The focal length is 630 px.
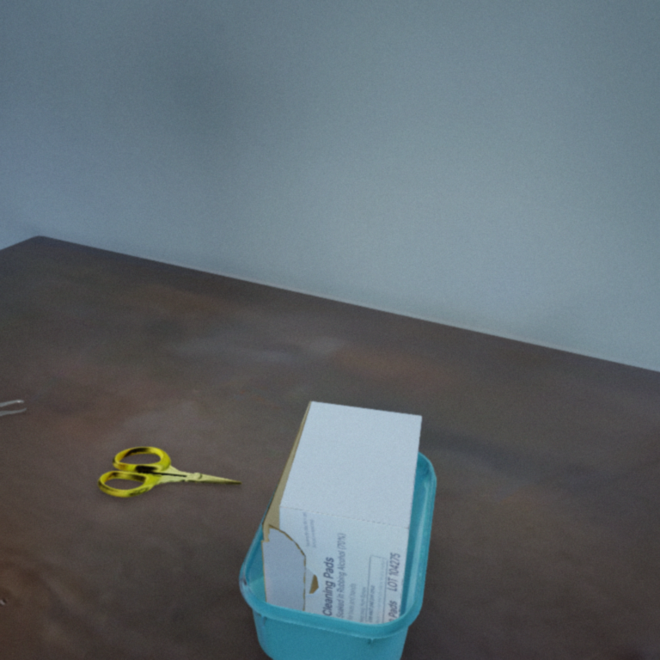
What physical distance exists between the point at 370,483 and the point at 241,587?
82 millimetres

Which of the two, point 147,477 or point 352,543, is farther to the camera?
point 147,477

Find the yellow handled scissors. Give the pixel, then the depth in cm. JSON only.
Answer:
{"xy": [161, 475], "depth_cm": 46.6}

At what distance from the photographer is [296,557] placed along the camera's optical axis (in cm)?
30.6

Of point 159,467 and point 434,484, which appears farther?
point 159,467

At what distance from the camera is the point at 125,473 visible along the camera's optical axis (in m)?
0.466

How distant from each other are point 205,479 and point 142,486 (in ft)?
0.147

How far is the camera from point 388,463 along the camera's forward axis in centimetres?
33.2

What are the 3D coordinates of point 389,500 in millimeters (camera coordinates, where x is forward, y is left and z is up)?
(308, -29, -83)

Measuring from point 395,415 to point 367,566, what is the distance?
0.091 meters

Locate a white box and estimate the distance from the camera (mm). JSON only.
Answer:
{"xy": [337, 516], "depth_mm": 299}

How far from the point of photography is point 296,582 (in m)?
0.315

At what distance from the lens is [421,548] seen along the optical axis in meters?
0.337

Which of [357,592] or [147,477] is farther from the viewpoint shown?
[147,477]

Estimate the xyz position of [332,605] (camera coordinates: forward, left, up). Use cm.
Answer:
(33.0, -0.1, -14.4)

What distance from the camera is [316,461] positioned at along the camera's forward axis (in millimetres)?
333

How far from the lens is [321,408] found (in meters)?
0.374

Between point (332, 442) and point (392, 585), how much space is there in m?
0.079

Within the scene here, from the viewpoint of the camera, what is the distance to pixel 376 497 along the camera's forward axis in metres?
0.310
